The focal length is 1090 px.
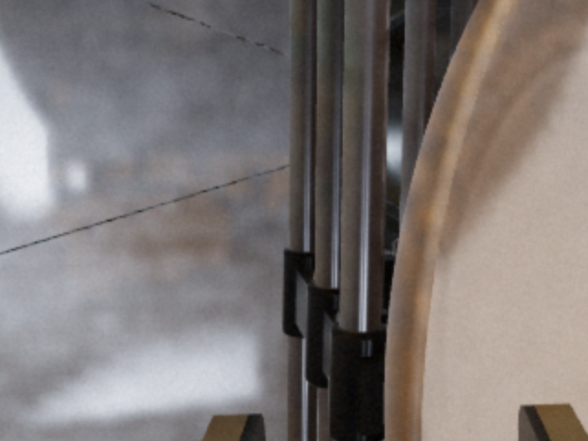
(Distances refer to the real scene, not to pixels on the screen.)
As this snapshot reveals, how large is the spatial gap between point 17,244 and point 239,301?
8.1cm

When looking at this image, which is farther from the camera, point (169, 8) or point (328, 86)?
point (169, 8)

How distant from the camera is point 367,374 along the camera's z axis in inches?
7.28

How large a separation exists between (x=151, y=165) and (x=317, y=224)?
0.558ft

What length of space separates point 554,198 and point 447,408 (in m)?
0.05

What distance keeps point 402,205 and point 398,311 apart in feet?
0.35

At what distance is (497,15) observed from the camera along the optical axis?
15.6 centimetres

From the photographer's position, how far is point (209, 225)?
38.9 centimetres

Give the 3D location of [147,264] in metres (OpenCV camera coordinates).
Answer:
(-0.051, 0.015, 0.384)

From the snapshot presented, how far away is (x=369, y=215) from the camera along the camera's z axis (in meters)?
0.18

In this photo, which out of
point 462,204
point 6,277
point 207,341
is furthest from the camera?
point 207,341

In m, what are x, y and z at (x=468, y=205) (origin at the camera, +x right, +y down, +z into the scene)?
(0.033, -0.003, 0.204)

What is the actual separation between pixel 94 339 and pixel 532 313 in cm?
19.8

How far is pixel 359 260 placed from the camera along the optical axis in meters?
0.19

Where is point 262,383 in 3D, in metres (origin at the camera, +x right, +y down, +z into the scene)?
(-0.012, 0.061, 0.407)

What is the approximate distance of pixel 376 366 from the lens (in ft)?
0.61

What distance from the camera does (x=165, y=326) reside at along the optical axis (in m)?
0.39

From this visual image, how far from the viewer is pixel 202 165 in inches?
15.13

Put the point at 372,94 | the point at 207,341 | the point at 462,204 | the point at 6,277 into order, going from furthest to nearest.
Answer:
the point at 207,341, the point at 6,277, the point at 462,204, the point at 372,94

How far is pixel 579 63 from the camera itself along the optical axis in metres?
0.23

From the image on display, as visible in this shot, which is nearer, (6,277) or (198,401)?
(6,277)

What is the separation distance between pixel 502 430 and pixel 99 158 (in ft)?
0.64

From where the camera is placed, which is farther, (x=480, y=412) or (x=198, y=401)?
(x=198, y=401)
